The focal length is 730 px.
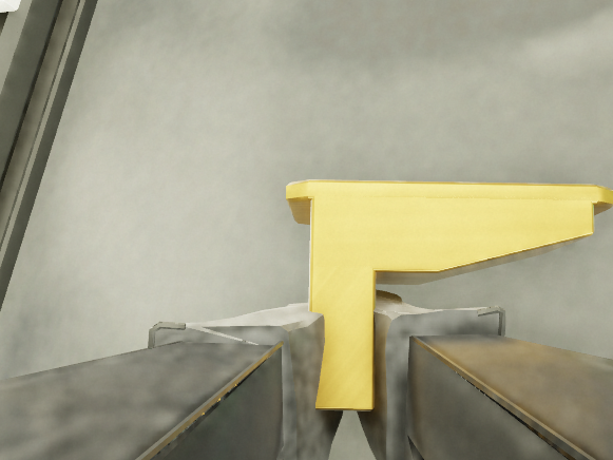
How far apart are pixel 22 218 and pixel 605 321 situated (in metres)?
0.127

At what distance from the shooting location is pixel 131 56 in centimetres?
17.2

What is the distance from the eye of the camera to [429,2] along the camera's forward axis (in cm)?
13.8

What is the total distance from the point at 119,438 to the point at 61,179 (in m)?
0.146

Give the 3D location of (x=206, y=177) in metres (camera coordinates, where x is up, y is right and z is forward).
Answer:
(0.011, -0.020, 0.150)

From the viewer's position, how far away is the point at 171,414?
0.125 feet

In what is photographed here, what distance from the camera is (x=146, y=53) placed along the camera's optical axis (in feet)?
0.558

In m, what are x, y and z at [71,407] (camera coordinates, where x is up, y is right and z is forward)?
(-0.009, -0.012, 0.039)

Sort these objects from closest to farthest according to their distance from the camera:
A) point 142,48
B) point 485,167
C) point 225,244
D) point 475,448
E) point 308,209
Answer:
1. point 475,448
2. point 308,209
3. point 485,167
4. point 225,244
5. point 142,48

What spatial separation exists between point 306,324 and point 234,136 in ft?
0.299

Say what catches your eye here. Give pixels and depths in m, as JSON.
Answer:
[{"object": "golden-yellow angled block", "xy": [506, 226], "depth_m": 0.069}]

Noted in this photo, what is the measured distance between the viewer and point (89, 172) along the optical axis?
0.167 metres

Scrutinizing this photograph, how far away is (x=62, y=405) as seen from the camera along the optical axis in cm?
3.9

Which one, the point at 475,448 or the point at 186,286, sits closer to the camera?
the point at 475,448

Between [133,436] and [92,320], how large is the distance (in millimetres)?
124

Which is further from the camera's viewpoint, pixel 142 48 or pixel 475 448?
pixel 142 48

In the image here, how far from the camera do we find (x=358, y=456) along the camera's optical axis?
11.8 cm

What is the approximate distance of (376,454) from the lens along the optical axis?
7.4 centimetres
